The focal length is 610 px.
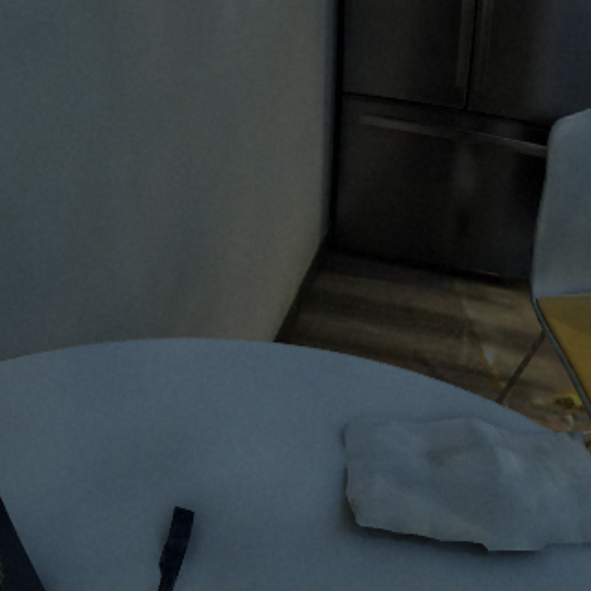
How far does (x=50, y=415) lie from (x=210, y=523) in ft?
0.470

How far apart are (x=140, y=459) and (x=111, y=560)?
0.076 metres

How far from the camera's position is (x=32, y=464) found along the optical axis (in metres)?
0.357

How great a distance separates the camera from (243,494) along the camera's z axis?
1.168 ft

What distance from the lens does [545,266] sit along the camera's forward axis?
1050mm

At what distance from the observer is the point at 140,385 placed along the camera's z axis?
1.396ft

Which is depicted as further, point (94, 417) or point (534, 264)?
point (534, 264)

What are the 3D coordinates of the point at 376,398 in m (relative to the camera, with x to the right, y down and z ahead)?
(0.058, 0.072, 0.430)

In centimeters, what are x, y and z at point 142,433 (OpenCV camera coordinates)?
(-10.0, 9.2, 38.9)

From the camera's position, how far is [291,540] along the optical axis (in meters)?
0.332

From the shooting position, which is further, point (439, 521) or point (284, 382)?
point (284, 382)

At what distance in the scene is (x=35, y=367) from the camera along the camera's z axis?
432mm

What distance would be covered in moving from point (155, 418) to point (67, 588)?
13.7cm

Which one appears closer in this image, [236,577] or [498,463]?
[236,577]

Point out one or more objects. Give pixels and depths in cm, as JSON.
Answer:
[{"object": "dark wavy strip", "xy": [173, 560], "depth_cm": 31.2}]

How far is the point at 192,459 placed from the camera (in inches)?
14.77

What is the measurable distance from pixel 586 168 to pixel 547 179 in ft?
0.425

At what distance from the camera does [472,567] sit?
321 mm
